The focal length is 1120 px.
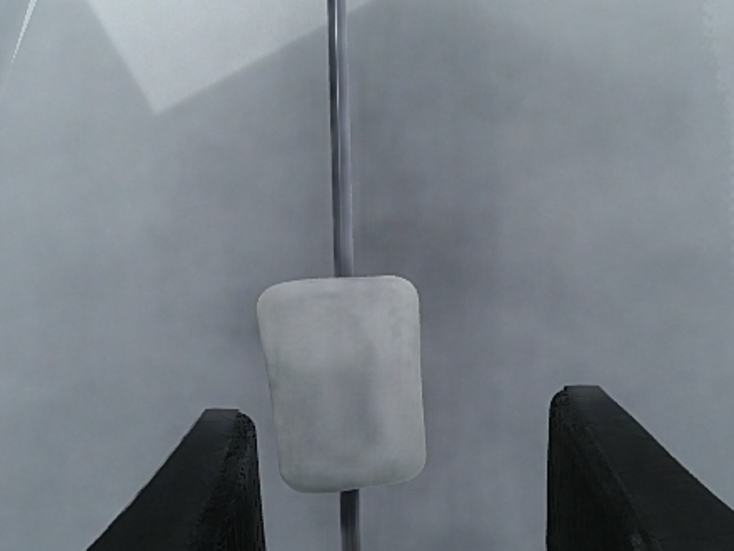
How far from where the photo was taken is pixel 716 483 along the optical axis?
189 mm

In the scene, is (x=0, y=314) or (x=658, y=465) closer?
(x=658, y=465)

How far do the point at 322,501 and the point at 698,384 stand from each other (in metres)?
0.067

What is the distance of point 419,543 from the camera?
0.613 ft

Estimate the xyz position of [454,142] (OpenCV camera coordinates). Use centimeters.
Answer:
(1.6, -2.4, 19.8)

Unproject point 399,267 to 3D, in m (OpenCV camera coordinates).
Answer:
(0.006, -0.001, 0.194)

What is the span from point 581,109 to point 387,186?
0.038m

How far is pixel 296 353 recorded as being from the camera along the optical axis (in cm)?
13.6

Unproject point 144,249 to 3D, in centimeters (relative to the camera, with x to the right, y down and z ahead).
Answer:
(-3.9, -0.5, 19.5)

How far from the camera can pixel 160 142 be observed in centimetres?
19.9

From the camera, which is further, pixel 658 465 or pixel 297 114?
pixel 297 114

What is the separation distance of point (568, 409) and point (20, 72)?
0.434 feet

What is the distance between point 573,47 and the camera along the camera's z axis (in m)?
0.201

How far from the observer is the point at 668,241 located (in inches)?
7.68

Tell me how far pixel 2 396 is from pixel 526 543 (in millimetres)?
92

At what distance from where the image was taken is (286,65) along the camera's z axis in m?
0.201

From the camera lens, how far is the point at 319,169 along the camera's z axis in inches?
7.77

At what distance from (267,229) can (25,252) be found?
0.042 m

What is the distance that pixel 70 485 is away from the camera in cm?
18.9

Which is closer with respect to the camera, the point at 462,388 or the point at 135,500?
the point at 135,500
